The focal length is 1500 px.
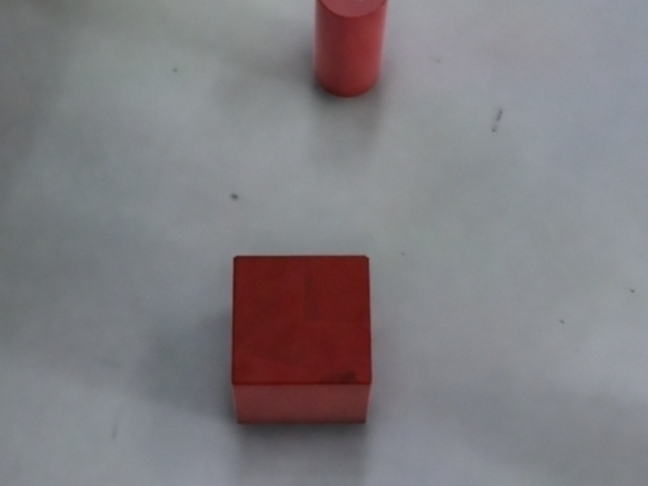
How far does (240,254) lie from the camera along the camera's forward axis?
599 millimetres

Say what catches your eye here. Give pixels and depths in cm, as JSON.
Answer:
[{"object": "red cube", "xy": [320, 307], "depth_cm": 53.8}, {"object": "red cylinder", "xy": [338, 40], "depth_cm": 58.9}]

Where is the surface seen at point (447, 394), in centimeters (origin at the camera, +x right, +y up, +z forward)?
(4.7, -5.8, 57.8)

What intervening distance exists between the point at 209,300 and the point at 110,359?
0.045 metres

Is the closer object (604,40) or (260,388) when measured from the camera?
(260,388)

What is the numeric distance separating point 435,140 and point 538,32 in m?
0.069

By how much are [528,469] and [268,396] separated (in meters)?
0.105

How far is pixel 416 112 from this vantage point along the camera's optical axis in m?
0.626

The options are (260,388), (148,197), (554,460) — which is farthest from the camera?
(148,197)

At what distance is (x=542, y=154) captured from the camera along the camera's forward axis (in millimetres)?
620

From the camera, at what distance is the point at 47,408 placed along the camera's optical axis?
57.2cm

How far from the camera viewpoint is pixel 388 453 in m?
0.568

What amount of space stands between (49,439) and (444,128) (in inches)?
8.03

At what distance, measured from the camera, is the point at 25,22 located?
0.639 metres

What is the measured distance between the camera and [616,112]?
62.8 cm

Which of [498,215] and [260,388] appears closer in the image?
[260,388]

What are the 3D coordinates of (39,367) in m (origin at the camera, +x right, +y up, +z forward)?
(-0.110, -0.048, 0.578)

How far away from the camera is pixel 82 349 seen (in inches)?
22.89
